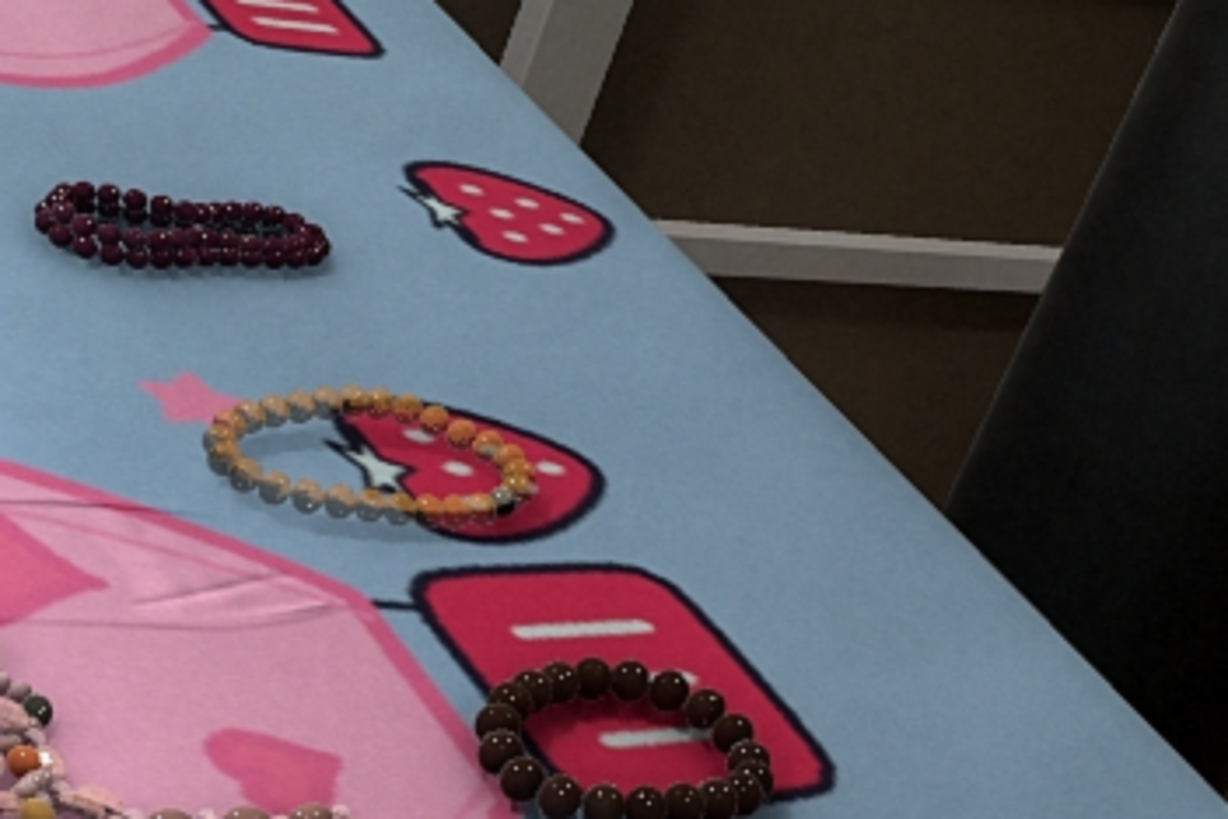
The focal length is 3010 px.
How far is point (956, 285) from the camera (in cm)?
184.6
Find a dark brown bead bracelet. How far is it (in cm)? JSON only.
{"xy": [495, 761], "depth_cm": 64.2}
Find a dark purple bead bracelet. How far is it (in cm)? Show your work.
Location: (57, 218)
Opposite edges: (35, 213), (328, 254)
Span in pixels = √((328 - 35)² + (254 - 213)²) = 296 px
True span ≈ 7.9 cm
Depth = focal length · true span / span in pixels = 3010 · 7.9 / 296 = 80.3 cm
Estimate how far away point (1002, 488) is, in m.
0.961
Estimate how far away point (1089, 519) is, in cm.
93.9
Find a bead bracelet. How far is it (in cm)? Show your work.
Location: (502, 460)
Opposite edges: (206, 429), (535, 481)
Span in pixels = √((535 - 206)² + (481 - 429)²) = 333 px
True span ≈ 8.0 cm
Depth = focal length · true span / span in pixels = 3010 · 8.0 / 333 = 72.3 cm
